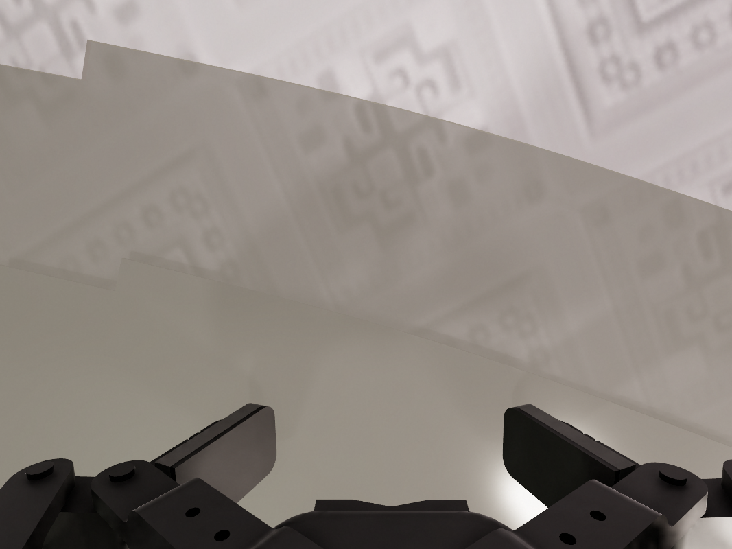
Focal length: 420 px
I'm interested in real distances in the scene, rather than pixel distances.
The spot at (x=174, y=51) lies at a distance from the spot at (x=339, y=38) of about 4.9 cm.
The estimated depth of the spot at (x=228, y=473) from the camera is 11.5 cm.
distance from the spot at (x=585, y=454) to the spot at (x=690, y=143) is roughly 9.4 cm
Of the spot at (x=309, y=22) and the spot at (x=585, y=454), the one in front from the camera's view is the spot at (x=585, y=454).
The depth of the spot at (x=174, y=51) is 12.6 cm.
